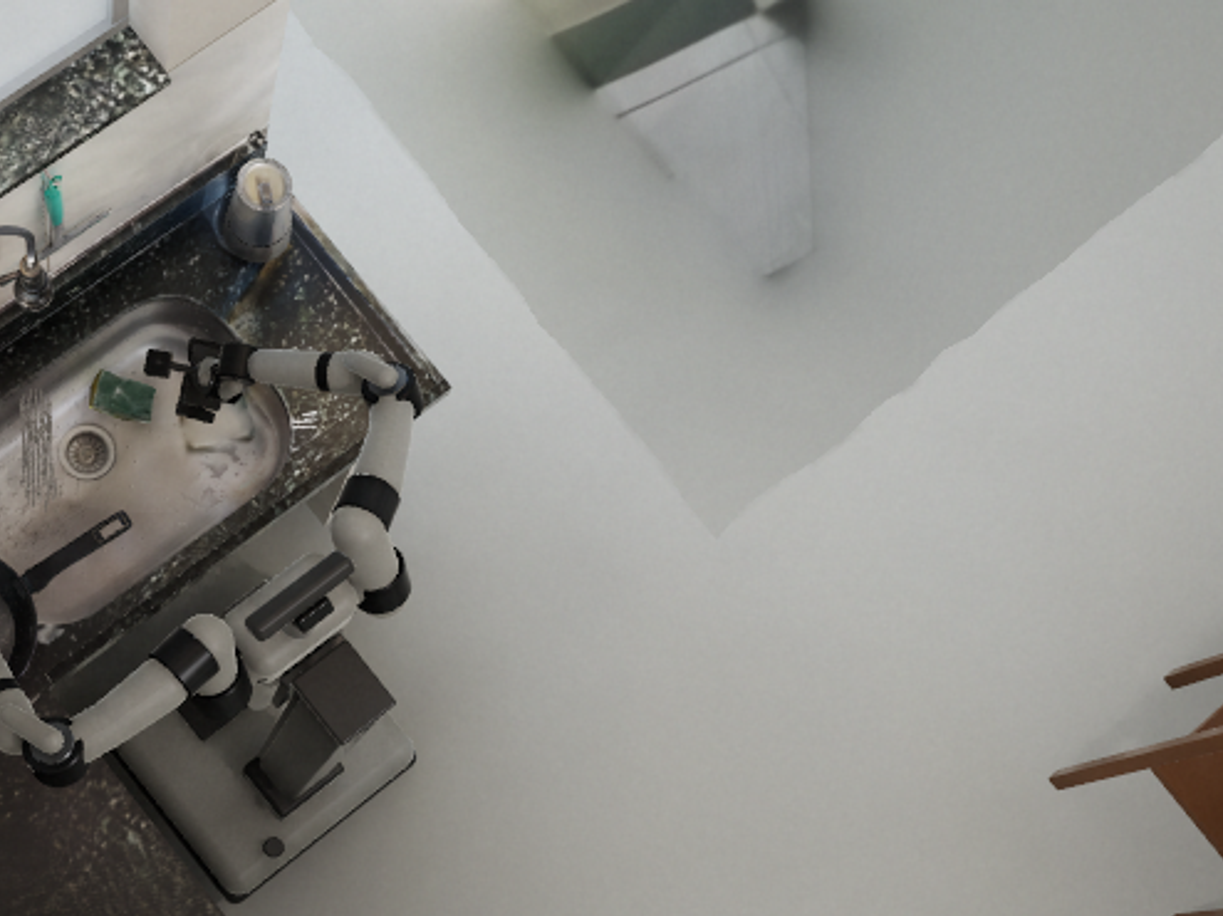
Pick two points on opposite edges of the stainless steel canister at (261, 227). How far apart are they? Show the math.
Physical size ≈ 11.1 cm
Edges: (225, 220), (289, 233)
Size in pixels = √((289 − 225)² + (233 − 220)²) = 65 px
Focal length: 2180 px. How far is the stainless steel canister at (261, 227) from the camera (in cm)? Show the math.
Distance = focal length × physical size ÷ size in pixels = 2180 × 11.1 ÷ 65 = 372.3 cm
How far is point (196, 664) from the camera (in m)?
3.123
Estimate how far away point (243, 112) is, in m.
3.565
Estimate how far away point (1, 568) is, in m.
3.555
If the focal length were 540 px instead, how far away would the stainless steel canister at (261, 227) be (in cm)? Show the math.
Distance = focal length × physical size ÷ size in pixels = 540 × 11.1 ÷ 65 = 92.2 cm
